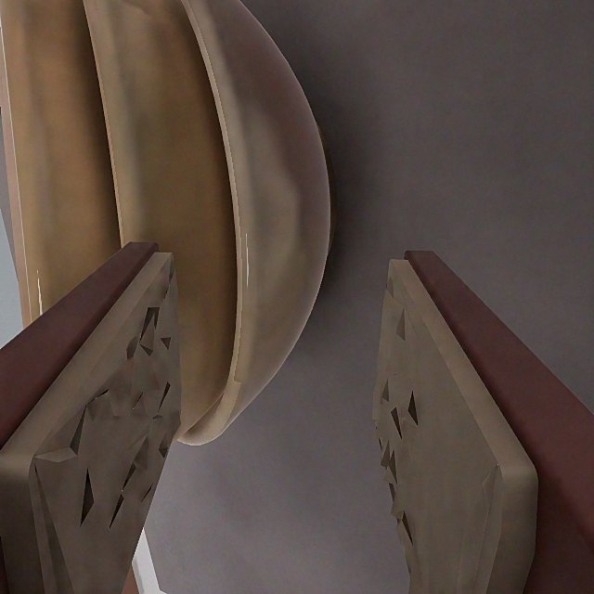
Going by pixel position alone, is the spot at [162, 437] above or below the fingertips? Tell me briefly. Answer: In the photo, the spot at [162, 437] is below the fingertips.
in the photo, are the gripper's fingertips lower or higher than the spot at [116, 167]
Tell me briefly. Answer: In the photo, the gripper's fingertips appear lower than the spot at [116, 167].
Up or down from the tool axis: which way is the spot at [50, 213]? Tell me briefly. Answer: Move up.
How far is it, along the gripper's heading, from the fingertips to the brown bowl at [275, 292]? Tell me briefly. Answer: The brown bowl at [275, 292]: 40 mm.
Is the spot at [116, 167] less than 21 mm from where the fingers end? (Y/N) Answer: N.
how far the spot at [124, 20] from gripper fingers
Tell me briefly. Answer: Approximately 60 mm.
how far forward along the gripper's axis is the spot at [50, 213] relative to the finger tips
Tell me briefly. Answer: Estimated 18 mm.
